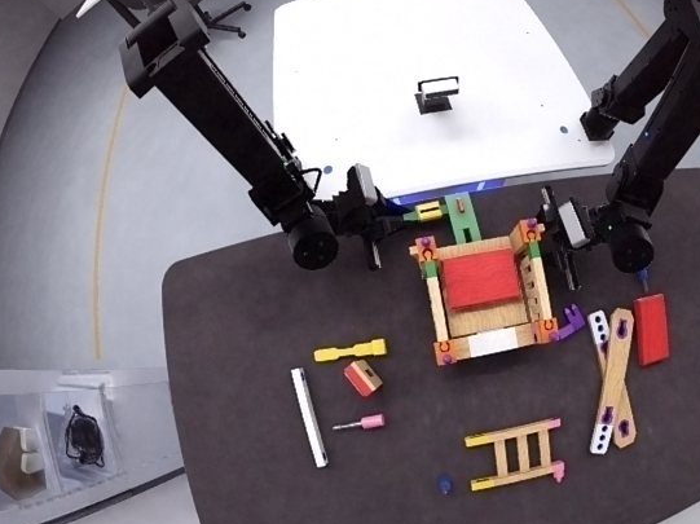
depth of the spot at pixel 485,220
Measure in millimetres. 561
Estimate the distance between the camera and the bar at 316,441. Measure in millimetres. 520
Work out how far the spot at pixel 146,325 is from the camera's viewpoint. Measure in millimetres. 1577
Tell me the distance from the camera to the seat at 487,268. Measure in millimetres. 465
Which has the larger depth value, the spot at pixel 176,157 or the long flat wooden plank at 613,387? spot at pixel 176,157
